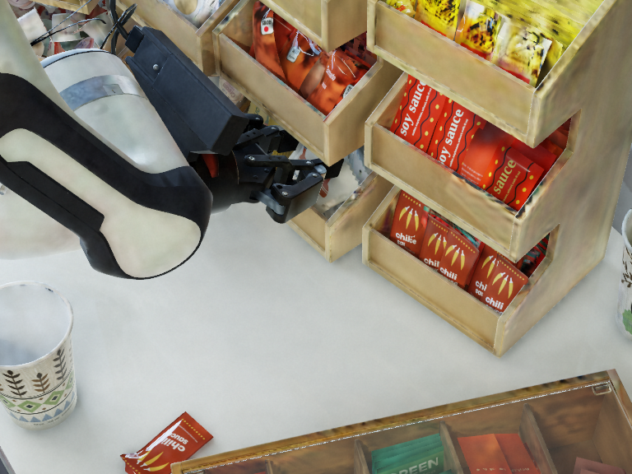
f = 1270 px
Operator: The red chili sauce packet located at x=458, y=254 — depth? A rough figure will do.
Robot: About 112 centimeters
Operator: Pixel x=505, y=264 — depth? A rough figure will do.
Robot: About 110 centimeters
Operator: The wooden tiered condiment organizer located at x=563, y=200 — depth? A rough figure will do.
Robot: About 103 centimeters
Operator: Pixel x=165, y=135 — depth? A rough figure will do.
Robot: About 91 centimeters
Operator: Pixel x=616, y=102 — depth? A rough figure will do.
Robot: About 101 centimeters
Operator: Pixel x=548, y=335 — depth? A rough figure will do.
Robot: About 114 centimeters
Operator: Is pixel x=39, y=142 less than 200 centimeters from the camera?
Robot: Yes
Operator: how far away is pixel x=146, y=104 from the camera in this shot
A rough figure will do.
Robot: About 92 centimeters
